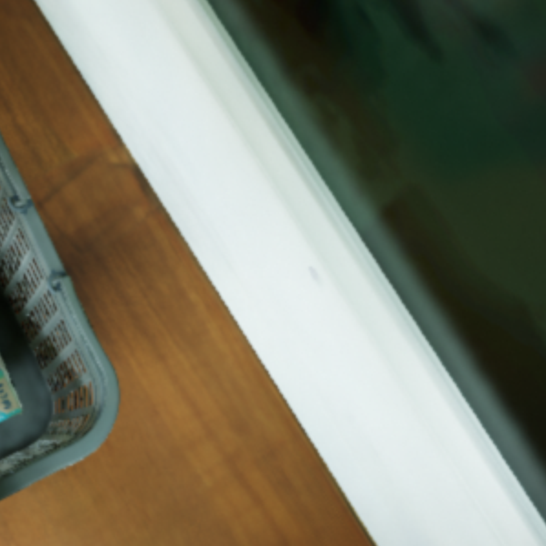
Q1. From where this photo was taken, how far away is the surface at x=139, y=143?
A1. 156 cm.

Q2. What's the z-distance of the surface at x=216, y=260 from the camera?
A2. 154 cm.

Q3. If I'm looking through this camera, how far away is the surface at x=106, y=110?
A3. 160 cm.

